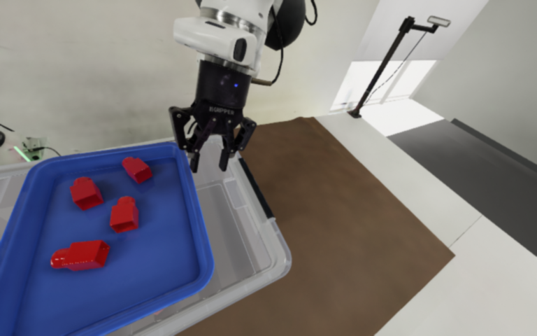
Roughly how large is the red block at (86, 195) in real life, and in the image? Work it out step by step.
Actual size ≈ 6.0 cm
Edges: (79, 177), (91, 207)
Size in pixels = √((91 − 79)² + (207 − 177)²) = 32 px
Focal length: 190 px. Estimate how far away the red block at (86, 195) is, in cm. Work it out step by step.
Depth = focal length × actual size / size in pixels = 190 × 6.0 / 32 = 35.6 cm
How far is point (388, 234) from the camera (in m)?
0.629
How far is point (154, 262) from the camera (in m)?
0.310
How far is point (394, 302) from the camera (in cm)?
49.3
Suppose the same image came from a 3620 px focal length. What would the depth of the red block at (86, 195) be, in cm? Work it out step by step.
Depth = focal length × actual size / size in pixels = 3620 × 6.0 / 32 = 678.8 cm
